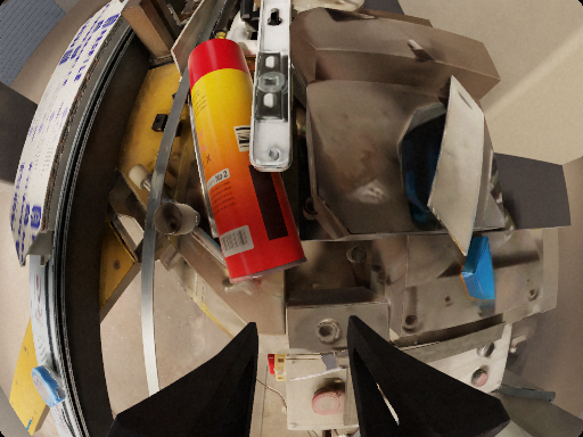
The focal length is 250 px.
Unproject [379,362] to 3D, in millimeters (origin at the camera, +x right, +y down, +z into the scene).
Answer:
(26, 42, 61)

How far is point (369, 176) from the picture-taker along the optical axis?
15.2 centimetres

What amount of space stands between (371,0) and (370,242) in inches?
15.20

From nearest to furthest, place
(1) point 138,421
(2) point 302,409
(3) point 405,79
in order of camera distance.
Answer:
1. (1) point 138,421
2. (3) point 405,79
3. (2) point 302,409

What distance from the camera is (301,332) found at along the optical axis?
7.18 inches

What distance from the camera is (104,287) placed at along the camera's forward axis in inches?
9.36

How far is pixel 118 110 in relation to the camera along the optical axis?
0.782ft

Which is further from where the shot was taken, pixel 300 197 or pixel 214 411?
pixel 300 197

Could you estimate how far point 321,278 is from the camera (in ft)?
0.894

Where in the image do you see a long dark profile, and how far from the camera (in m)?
(81, 329), 0.196 m

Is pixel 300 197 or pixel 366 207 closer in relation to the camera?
pixel 366 207

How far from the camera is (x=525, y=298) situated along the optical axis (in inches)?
6.13

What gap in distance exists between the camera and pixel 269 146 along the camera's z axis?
17.4cm

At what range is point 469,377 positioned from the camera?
0.839ft

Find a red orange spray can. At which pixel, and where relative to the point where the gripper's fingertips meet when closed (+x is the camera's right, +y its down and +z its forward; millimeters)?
(260, 244), offset (-27, -33, 67)

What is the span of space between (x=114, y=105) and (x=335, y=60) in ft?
0.860

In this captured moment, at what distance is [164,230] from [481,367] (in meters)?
0.460

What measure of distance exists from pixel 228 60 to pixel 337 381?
15.16 inches

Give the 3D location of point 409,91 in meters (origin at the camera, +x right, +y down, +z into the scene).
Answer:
(0.090, -0.097, 0.158)
